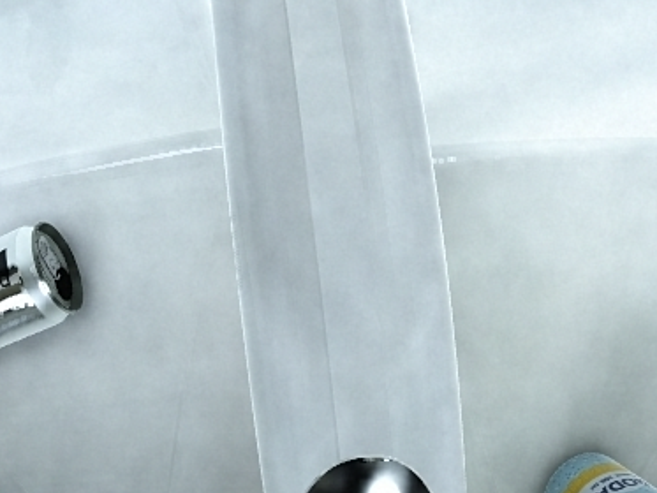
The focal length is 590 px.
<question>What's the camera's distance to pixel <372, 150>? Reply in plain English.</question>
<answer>Judging by eye, pixel <372, 150> is 0.137 meters from the camera.</answer>
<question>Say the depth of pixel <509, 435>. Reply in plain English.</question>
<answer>Looking through the camera, pixel <509, 435> is about 0.374 meters away.</answer>
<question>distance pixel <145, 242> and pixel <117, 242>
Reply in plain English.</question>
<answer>Measured point to point, pixel <145, 242> and pixel <117, 242> are 0.018 meters apart.</answer>
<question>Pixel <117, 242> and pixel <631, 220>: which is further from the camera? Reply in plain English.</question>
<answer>Comparing how far pixel <117, 242> and pixel <631, 220> are from the camera, the farther is pixel <631, 220>.</answer>
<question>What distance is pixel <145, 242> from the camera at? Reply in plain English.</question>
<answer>The range from the camera to pixel <145, 242> is 0.332 meters.</answer>
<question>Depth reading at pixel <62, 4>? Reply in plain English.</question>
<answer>Seen from the camera, pixel <62, 4> lies at a depth of 0.164 meters.</answer>
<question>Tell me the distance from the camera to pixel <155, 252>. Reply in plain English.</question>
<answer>The distance between the lens and pixel <155, 252> is 0.331 meters.</answer>
